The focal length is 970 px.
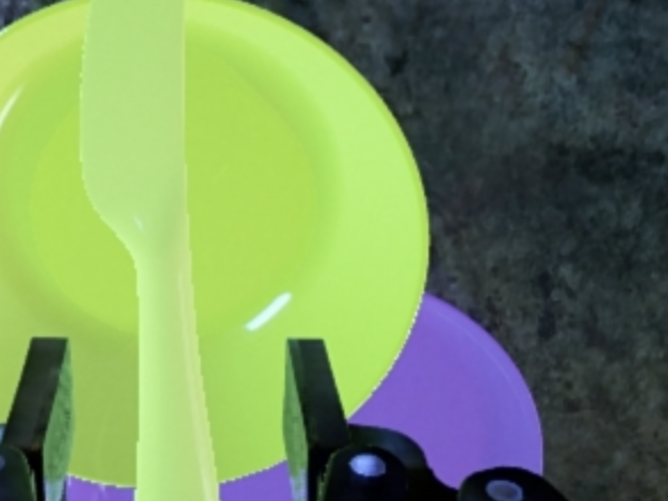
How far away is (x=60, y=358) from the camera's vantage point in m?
0.17

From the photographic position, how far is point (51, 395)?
15.8cm

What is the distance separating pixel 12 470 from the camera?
0.444 ft

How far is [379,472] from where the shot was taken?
143 mm

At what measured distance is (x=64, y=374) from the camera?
0.17 metres

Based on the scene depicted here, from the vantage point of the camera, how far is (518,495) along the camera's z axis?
141 mm

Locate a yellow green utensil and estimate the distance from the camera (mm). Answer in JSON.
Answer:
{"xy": [131, 7], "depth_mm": 184}

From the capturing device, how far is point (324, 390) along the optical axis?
0.547 feet
